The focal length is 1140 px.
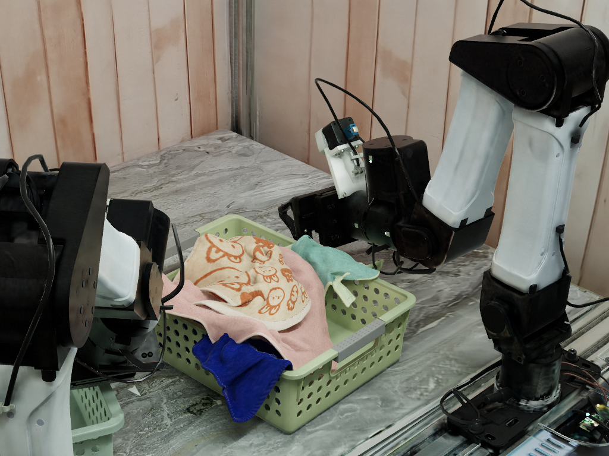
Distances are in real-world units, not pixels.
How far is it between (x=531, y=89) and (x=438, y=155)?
607mm

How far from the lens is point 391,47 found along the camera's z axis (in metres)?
1.647

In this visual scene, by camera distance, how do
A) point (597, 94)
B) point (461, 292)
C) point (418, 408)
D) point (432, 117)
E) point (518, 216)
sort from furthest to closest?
point (432, 117) > point (461, 292) > point (418, 408) > point (518, 216) > point (597, 94)

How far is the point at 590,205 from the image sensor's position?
58.55 inches

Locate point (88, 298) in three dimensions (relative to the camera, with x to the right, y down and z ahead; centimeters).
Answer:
(-13.5, 4.4, 70.9)

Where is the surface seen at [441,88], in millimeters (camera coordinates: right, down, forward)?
(193, -198, 1606)

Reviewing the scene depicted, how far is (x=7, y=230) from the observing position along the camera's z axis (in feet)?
2.434

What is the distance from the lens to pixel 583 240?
1.509 metres

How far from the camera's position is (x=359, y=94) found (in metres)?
1.718

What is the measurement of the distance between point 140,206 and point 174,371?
0.304 meters

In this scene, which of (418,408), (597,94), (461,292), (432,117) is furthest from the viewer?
(432,117)

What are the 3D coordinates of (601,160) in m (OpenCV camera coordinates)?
(0.380, -0.086, 1.456)

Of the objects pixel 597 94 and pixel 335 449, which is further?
pixel 335 449

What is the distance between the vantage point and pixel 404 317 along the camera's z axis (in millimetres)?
1256

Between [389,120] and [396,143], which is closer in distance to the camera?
[396,143]

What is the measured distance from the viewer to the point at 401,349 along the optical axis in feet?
4.203

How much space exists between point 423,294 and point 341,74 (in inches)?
17.86

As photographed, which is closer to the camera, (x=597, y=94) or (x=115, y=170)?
(x=597, y=94)

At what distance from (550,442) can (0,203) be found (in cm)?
66.6

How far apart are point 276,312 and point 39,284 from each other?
53.7 centimetres

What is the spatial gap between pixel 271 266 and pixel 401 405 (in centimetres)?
20.6

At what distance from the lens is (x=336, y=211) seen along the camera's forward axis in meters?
1.348

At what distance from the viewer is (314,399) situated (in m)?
1.176
